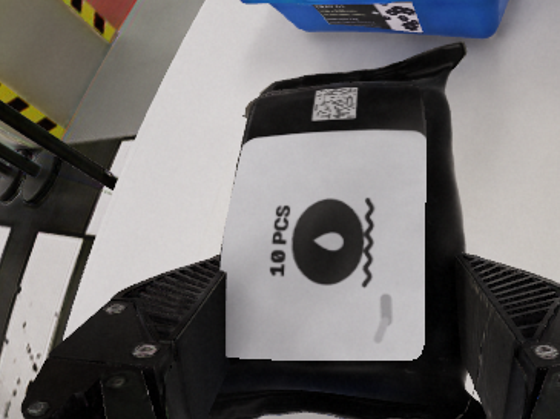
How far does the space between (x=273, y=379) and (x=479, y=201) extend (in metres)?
0.207

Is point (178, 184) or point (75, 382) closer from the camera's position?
point (75, 382)

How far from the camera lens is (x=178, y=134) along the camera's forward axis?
46.3 cm

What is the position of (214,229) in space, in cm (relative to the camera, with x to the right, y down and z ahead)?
(-5.3, 1.6, 38.3)

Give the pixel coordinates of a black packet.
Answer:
(326, 168)

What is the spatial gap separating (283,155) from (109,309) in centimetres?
6.5

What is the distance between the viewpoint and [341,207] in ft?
0.424

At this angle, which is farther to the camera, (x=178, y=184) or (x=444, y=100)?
(x=178, y=184)

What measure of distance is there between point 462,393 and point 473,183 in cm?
19.9

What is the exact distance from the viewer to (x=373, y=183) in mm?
130

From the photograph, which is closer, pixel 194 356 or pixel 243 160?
pixel 194 356

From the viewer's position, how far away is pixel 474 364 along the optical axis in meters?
0.107

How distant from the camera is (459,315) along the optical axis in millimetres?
126

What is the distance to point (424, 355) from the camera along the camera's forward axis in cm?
11.5

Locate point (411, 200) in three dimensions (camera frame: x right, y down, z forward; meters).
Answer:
(0.036, -0.003, 0.127)

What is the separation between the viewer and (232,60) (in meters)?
0.473

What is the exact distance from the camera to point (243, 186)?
0.136m

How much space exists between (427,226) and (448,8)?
0.787 feet
